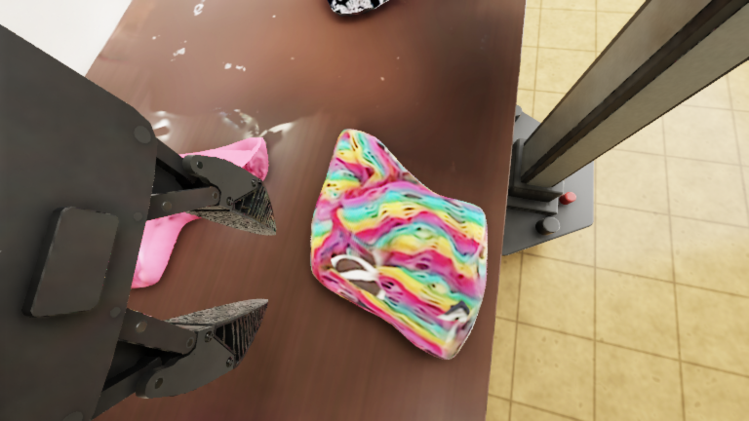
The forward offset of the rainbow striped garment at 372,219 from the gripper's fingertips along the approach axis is ten centimetres.
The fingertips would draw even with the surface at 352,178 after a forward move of twelve centimetres.
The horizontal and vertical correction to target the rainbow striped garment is seven centimetres to the right and five centimetres up.
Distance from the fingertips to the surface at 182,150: thirty-six centimetres.
